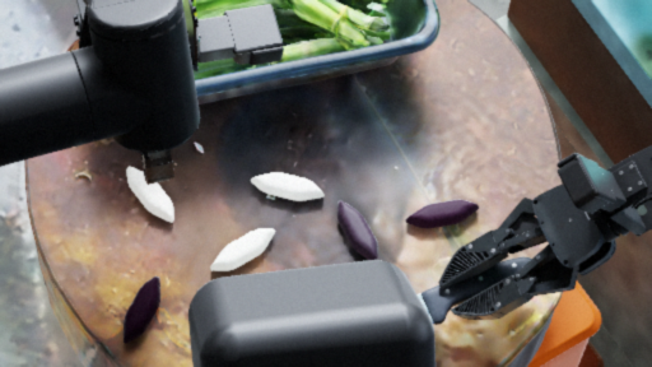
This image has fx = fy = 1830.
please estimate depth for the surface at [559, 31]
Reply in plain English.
It's about 2.03m away.
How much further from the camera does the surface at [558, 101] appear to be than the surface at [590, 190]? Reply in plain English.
Looks like 0.48m.
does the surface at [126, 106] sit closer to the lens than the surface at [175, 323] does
Yes
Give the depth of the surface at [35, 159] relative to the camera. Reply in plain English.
About 1.89m.
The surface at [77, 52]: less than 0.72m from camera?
No
